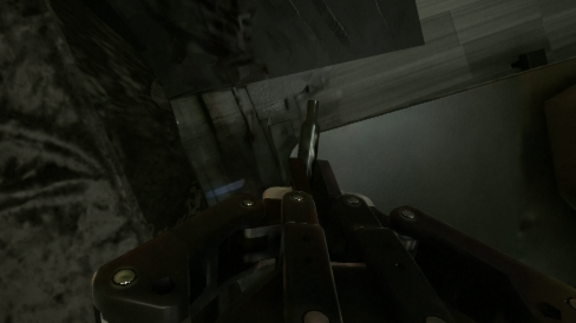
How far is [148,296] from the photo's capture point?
0.253 feet

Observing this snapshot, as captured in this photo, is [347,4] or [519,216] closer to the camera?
[519,216]

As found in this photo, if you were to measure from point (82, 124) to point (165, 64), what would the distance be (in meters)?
0.905

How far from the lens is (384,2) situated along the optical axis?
1169 mm

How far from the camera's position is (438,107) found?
226 millimetres

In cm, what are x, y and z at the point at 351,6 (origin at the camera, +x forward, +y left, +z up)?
(113.1, -20.6, 51.1)

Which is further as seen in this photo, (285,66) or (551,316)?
(285,66)

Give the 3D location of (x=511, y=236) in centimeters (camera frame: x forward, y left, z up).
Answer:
(24.1, -14.6, -4.9)

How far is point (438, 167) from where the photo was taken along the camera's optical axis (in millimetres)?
228

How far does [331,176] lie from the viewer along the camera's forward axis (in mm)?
153

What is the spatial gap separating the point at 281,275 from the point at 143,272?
0.035 metres

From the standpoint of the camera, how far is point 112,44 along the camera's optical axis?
1.022 feet

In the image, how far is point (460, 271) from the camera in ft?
0.366

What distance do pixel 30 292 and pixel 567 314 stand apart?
25.5 cm

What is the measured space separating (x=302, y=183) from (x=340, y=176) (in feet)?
0.253

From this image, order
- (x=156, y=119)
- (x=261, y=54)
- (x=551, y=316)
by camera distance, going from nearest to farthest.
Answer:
(x=551, y=316), (x=156, y=119), (x=261, y=54)

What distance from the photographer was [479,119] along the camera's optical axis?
0.232m
